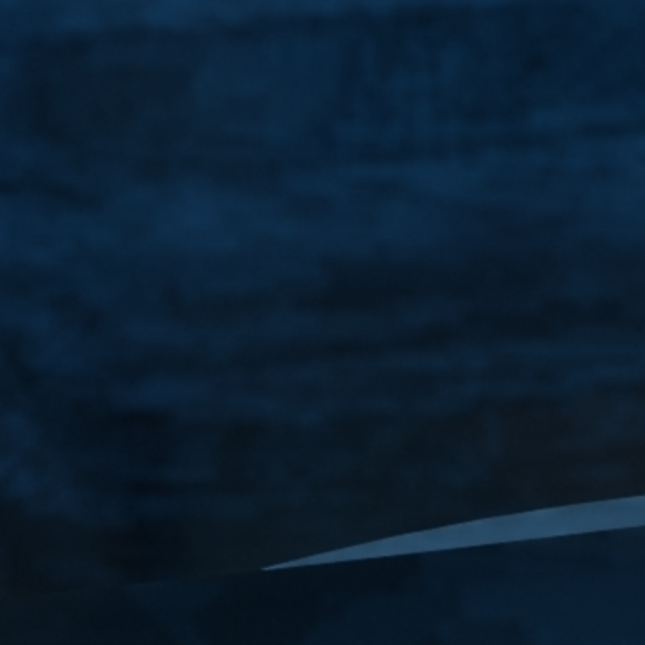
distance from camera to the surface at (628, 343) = 25.0 centimetres
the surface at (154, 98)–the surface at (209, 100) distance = 0.5 centimetres
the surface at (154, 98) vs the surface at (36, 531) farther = the surface at (36, 531)
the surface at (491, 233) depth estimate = 24.0 centimetres
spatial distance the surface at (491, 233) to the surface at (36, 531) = 5.8 centimetres
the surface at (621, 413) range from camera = 25.7 centimetres
